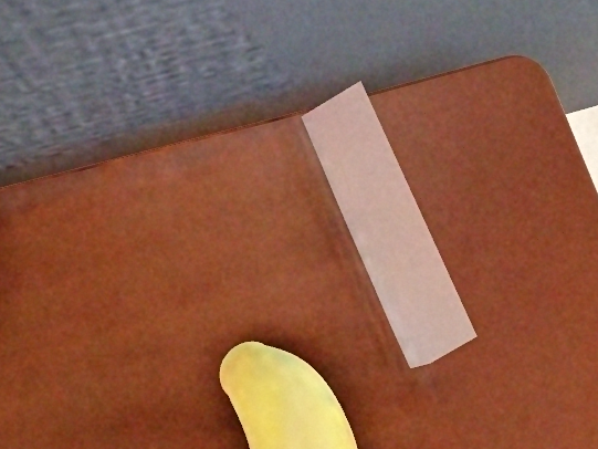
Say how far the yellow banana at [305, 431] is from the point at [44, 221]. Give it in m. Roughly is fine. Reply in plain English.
Roughly 0.11 metres.
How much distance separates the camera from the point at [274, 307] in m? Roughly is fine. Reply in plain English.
About 0.22 metres.
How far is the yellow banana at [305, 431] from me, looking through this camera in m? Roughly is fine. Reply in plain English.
I'd estimate 0.19 metres.
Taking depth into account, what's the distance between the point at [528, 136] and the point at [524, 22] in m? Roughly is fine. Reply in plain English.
Just about 0.04 metres.
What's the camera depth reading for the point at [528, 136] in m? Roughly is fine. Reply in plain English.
Maybe 0.24 metres.
